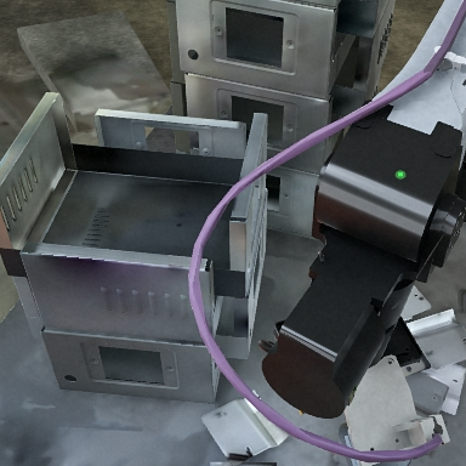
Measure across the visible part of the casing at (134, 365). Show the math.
Physical size ≈ 15.8 cm
Endpoints: (48, 357), (219, 374)
Size in the image = √((219 − 48)² + (374 − 357)²) = 172 px
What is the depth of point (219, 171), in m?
0.68
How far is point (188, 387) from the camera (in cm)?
63.2
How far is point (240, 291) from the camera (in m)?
0.58
